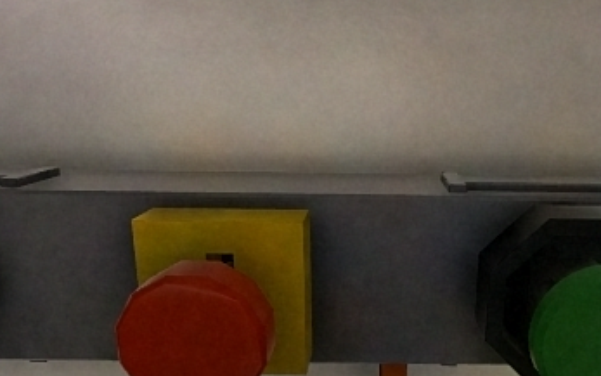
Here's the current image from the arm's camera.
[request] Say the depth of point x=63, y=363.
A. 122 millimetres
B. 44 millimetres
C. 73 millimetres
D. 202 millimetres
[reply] D.
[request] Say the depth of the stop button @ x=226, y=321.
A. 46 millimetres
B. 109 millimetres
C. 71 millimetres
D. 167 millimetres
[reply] B.
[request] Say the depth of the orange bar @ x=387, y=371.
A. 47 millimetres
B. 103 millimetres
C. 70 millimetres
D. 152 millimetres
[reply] D.
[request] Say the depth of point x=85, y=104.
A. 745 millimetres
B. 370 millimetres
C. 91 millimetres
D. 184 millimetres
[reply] D.
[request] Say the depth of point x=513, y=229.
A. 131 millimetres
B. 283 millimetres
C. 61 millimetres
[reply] A.
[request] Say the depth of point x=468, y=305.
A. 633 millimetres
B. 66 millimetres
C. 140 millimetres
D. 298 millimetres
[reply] C.
